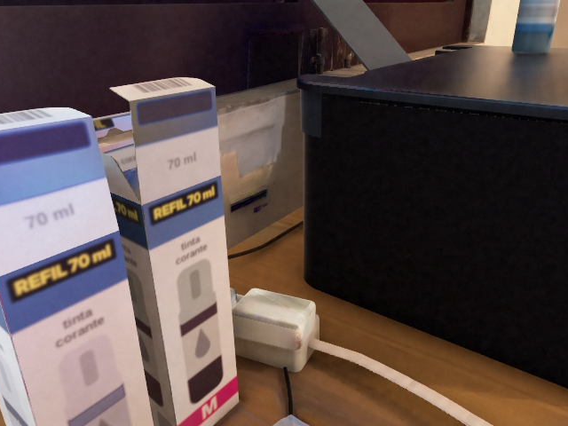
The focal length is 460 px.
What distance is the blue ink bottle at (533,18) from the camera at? 46.8 cm
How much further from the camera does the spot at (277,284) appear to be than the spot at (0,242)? 27.4 cm
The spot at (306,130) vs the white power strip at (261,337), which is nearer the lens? the white power strip at (261,337)
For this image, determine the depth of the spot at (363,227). 35.5 cm
